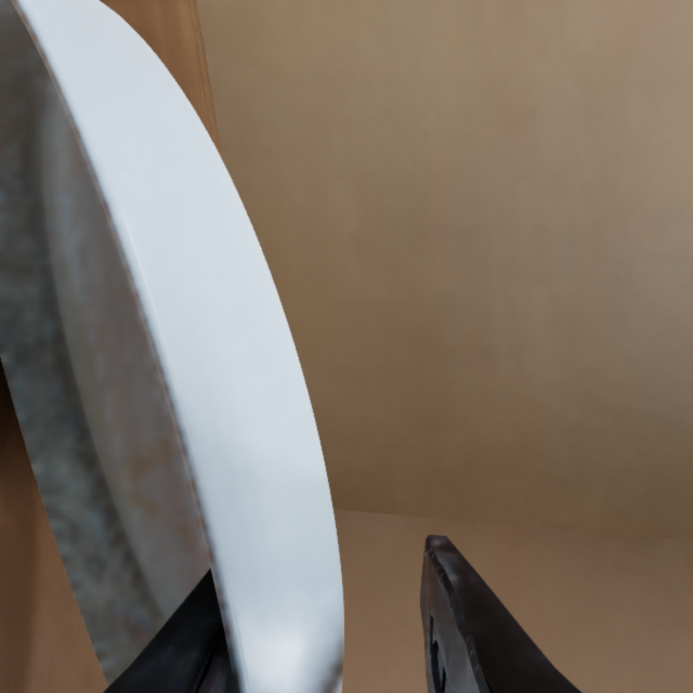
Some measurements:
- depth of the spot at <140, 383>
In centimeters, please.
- 14.4 centimetres.
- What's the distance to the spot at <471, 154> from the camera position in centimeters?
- 40.2 centimetres.
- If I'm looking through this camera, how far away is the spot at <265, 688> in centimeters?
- 6.8 centimetres.
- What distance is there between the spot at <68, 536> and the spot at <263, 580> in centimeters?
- 17.0 centimetres.
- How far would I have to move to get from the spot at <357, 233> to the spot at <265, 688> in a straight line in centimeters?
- 39.4 centimetres.
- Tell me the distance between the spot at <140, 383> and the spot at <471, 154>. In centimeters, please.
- 31.8 centimetres.
